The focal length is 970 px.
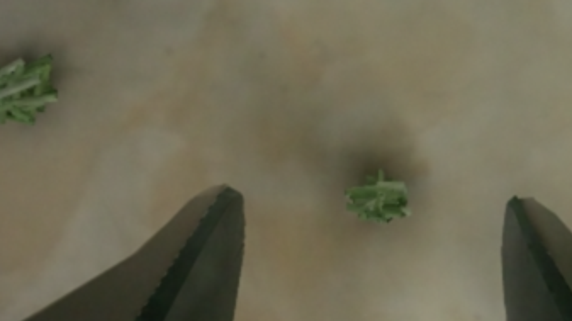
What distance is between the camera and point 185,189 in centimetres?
19.2

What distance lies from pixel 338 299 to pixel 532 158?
4.7 centimetres

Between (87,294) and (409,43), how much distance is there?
95 mm

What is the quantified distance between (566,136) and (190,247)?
0.300 ft

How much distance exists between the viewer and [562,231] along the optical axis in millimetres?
127

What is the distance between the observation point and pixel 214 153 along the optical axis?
7.47 inches

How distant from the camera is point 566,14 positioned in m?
0.176

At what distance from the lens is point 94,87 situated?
0.620 ft

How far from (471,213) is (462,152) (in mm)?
12

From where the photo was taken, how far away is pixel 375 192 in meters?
0.179

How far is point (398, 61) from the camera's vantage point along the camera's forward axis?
182mm

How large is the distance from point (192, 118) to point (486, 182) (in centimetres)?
5.8

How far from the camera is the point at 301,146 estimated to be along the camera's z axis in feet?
0.616

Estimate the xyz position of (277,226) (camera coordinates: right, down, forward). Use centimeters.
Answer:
(-0.2, 1.3, 19.2)

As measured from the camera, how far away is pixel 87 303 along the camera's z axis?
0.333 ft

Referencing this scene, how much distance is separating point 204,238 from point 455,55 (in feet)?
0.254

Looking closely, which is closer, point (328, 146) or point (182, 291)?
point (182, 291)

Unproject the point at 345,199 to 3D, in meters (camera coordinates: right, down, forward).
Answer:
(0.012, 0.008, 0.189)

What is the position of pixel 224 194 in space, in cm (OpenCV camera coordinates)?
(-0.9, 0.5, 14.3)
